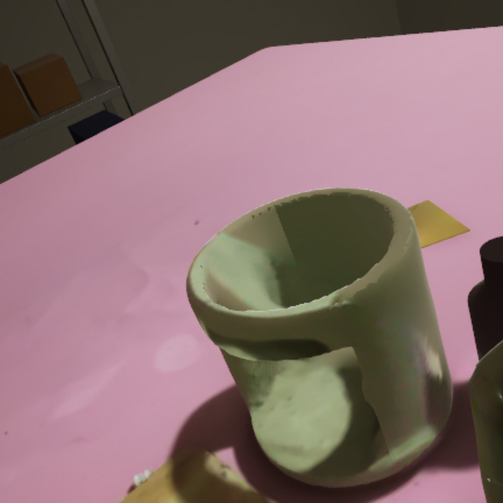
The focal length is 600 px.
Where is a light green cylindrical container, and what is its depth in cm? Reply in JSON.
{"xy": [320, 303], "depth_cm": 16.5}
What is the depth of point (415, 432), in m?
0.191
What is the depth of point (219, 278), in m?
0.218
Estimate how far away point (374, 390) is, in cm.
17.8
